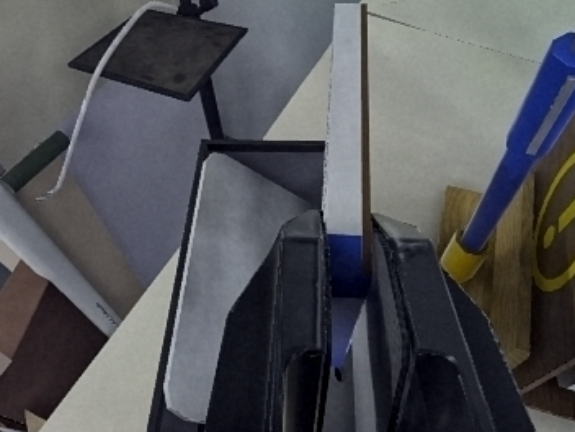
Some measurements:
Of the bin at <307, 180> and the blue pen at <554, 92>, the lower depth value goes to the blue pen.
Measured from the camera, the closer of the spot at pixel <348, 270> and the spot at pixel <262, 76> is the spot at pixel <348, 270>.
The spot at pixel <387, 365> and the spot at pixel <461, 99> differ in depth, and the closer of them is the spot at pixel <387, 365>.
